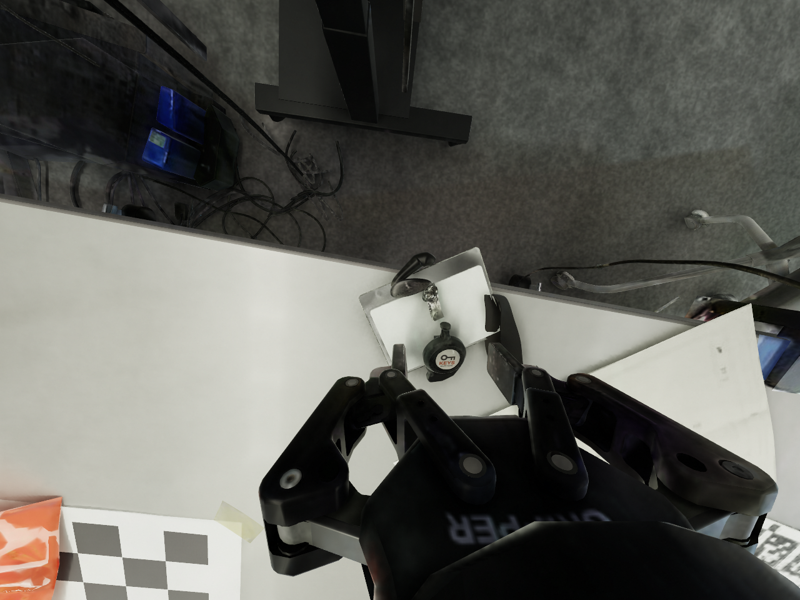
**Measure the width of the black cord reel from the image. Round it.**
1 inch

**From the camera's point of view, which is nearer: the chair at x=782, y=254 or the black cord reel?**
The black cord reel

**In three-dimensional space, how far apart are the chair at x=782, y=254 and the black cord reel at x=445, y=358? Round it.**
36 inches

